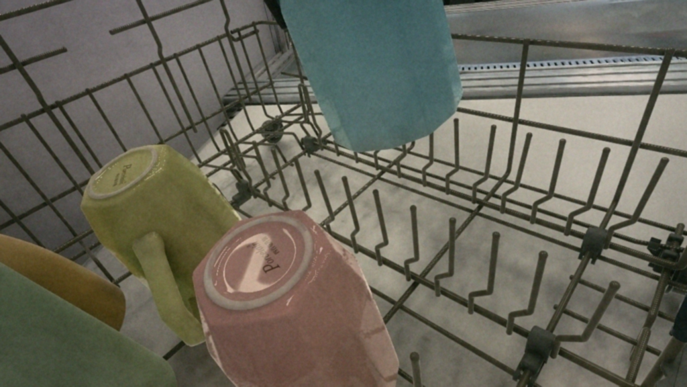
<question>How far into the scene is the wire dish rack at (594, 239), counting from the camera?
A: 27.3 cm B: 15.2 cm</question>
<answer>A</answer>
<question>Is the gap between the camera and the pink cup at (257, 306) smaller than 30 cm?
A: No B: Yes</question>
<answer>B</answer>
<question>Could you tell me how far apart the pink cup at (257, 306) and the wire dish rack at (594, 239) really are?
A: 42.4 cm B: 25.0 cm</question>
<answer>B</answer>
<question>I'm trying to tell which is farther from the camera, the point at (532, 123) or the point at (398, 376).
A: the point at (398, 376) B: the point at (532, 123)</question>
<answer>B</answer>
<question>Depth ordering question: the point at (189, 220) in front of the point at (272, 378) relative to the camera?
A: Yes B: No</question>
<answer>B</answer>
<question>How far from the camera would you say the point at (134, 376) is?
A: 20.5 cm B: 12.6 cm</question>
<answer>A</answer>
